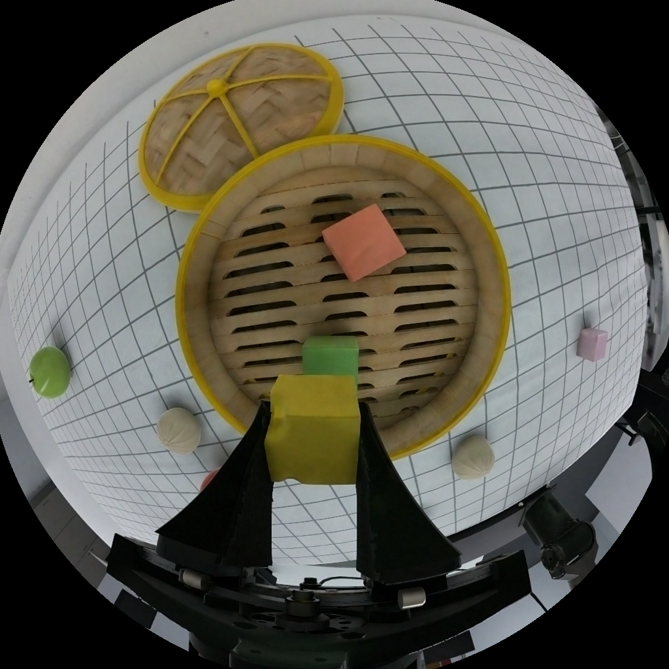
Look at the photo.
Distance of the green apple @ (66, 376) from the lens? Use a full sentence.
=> The green apple @ (66, 376) has a depth from the camera of 19.2 cm.
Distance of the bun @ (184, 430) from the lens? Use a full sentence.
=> The bun @ (184, 430) has a depth from the camera of 19.4 cm.
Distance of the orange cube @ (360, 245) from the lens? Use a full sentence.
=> The orange cube @ (360, 245) has a depth from the camera of 12.5 cm.
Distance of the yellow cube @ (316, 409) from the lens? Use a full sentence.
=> The yellow cube @ (316, 409) has a depth from the camera of 8.0 cm.
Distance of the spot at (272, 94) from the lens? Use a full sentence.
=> The spot at (272, 94) has a depth from the camera of 12.4 cm.
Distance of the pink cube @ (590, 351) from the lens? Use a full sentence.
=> The pink cube @ (590, 351) has a depth from the camera of 17.7 cm.
